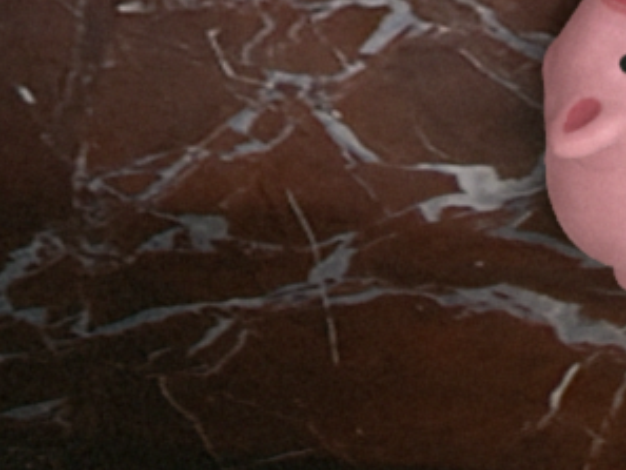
In terms of distance to the camera, which is greater: the spot at 428,321 or the spot at 424,83?
The spot at 428,321.
The spot at 228,165 is how far from the camera? Roughly is fine. Don't use digits.
Eight inches.
Give me the range from the camera to the spot at 315,163. Roughly is fine. Don't use digits.
Eight inches.
